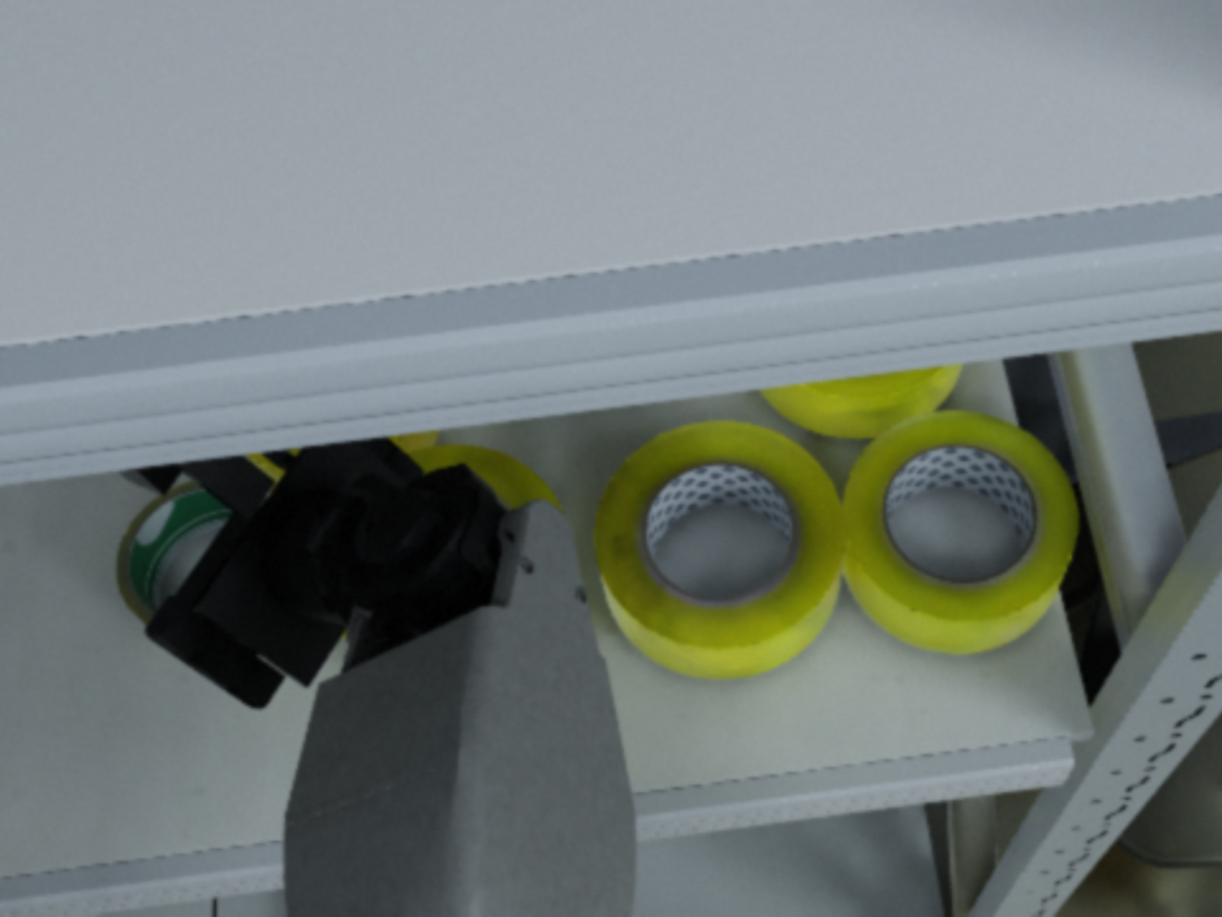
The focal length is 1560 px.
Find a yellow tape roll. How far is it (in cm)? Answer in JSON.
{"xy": [719, 627], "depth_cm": 79.6}
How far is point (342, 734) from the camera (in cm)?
54.4
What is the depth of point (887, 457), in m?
0.836
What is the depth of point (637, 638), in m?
0.825
